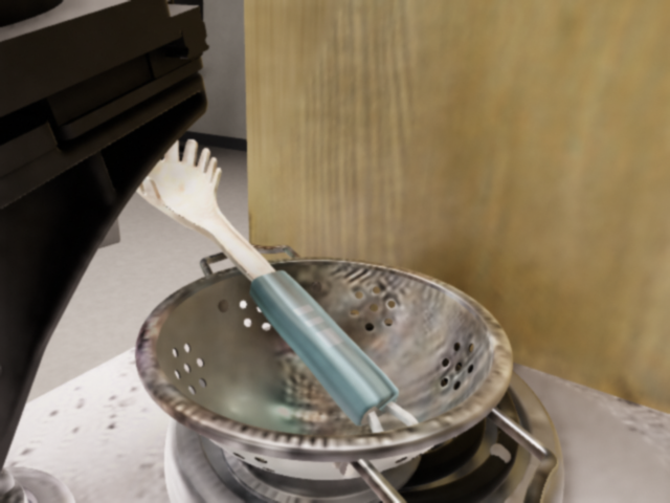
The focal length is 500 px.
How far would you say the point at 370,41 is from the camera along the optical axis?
218 millimetres

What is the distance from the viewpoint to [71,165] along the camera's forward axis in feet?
0.34

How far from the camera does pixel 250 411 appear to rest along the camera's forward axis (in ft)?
0.48

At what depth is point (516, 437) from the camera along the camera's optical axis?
0.10 metres

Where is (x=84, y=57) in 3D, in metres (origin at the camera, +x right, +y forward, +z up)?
(-0.047, 0.093, 0.036)

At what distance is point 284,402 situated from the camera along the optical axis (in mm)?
155

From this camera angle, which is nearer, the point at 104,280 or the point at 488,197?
the point at 488,197

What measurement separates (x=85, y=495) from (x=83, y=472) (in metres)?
0.01

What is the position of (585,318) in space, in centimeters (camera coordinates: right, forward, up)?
(10.3, 20.4, -2.7)

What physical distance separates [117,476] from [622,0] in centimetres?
22.7

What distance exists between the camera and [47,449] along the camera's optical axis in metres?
0.17

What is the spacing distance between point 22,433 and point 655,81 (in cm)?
24.9

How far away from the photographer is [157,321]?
0.14 meters

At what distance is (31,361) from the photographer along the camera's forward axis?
0.12m

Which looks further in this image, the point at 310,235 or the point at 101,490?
the point at 310,235

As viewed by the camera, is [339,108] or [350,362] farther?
[339,108]

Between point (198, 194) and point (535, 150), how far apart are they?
0.461 feet
